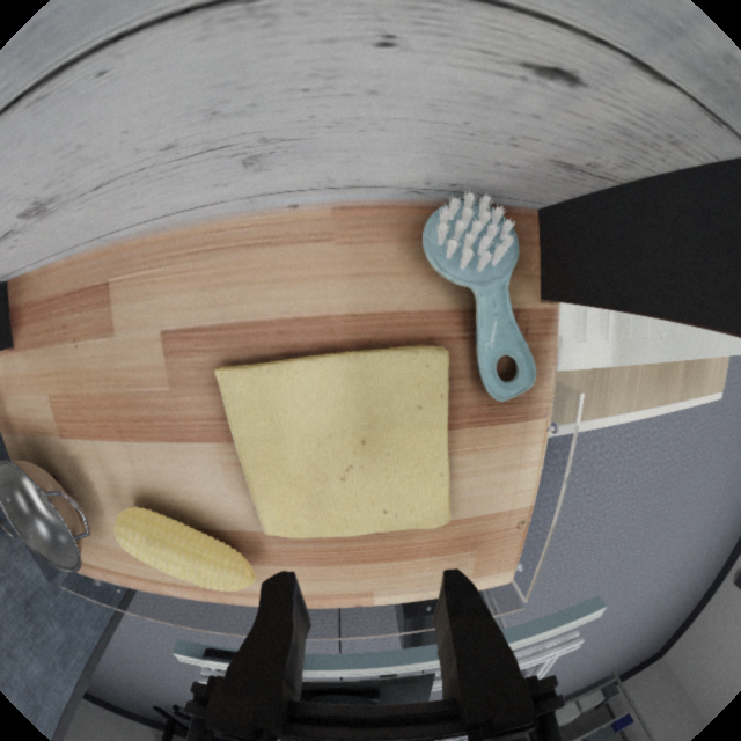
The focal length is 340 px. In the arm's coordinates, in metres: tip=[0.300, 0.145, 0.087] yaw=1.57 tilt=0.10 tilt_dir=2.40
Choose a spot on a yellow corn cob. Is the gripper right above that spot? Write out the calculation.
Yellow corn cob: pixel (208, 564)
Going straight down, the gripper lands at: (361, 487)
Offset right in the picture ≈ -0.086 m
Offset up in the picture ≈ -0.042 m
Picture right, in the arm's axes = (cos(yaw), sin(yaw)) = (cos(1.57), sin(1.57)) = (0.001, 1.000)
Picture up, in the arm's axes = (-sin(yaw), cos(yaw)) = (-1.000, 0.001)
Move = offset right × picture right + offset up × picture up = -0.086 × (0.001, 1.000) + (-0.042) × (-1.000, 0.001) = (0.042, -0.086) m
Goal = tip + move = (0.300, 0.145) + (0.042, -0.086) = (0.342, 0.059) m
Distance to move = √(0.042² + (-0.086)²) = 0.096 m
Lined up (within 0.02 m)? 0.096 ≥ 0.02, so no
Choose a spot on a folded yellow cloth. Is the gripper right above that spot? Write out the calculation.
Folded yellow cloth: pixel (373, 418)
Going straight down, the gripper lands at: (361, 487)
Offset right in the picture ≈ 0.005 m
Offset up in the picture ≈ 0.038 m
Picture right, in the arm's axes = (cos(yaw), sin(yaw)) = (cos(1.57), sin(1.57)) = (0.001, 1.000)
Picture up, in the arm's axes = (-sin(yaw), cos(yaw)) = (-1.000, 0.001)
Move = offset right × picture right + offset up × picture up = 0.005 × (0.001, 1.000) + 0.038 × (-1.000, 0.001) = (-0.038, 0.005) m
Goal = tip + move = (0.300, 0.145) + (-0.038, 0.005) = (0.262, 0.150) m
Distance to move = √((-0.038)² + 0.005²) = 0.038 m
Lined up (within 0.02 m)? 0.038 ≥ 0.02, so no
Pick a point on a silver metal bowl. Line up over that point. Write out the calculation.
Silver metal bowl: pixel (34, 504)
Going straight down, the gripper lands at: (361, 487)
Offset right in the picture ≈ -0.268 m
Offset up in the picture ≈ -0.047 m
Picture right, in the arm's axes = (cos(yaw), sin(yaw)) = (cos(1.57), sin(1.57)) = (0.001, 1.000)
Picture up, in the arm's axes = (-sin(yaw), cos(yaw)) = (-1.000, 0.001)
Move = offset right × picture right + offset up × picture up = -0.268 × (0.001, 1.000) + (-0.047) × (-1.000, 0.001) = (0.047, -0.268) m
Goal = tip + move = (0.300, 0.145) + (0.047, -0.268) = (0.347, -0.123) m
Distance to move = √(0.047² + (-0.268)²) = 0.272 m
Lined up before the move (within 0.02 m)? 0.272 ≥ 0.02, so no
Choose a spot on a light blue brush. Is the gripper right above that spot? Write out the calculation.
Light blue brush: pixel (476, 252)
Going straight down, the gripper lands at: (361, 487)
Offset right in the picture ≈ 0.047 m
Offset up in the picture ≈ 0.114 m
Picture right, in the arm's axes = (cos(yaw), sin(yaw)) = (cos(1.57), sin(1.57)) = (0.001, 1.000)
Picture up, in the arm's axes = (-sin(yaw), cos(yaw)) = (-1.000, 0.001)
Move = offset right × picture right + offset up × picture up = 0.047 × (0.001, 1.000) + 0.114 × (-1.000, 0.001) = (-0.114, 0.047) m
Goal = tip + move = (0.300, 0.145) + (-0.114, 0.047) = (0.186, 0.192) m
Distance to move = √((-0.114)² + 0.047²) = 0.123 m
Lined up (within 0.02 m)? 0.123 ≥ 0.02, so no
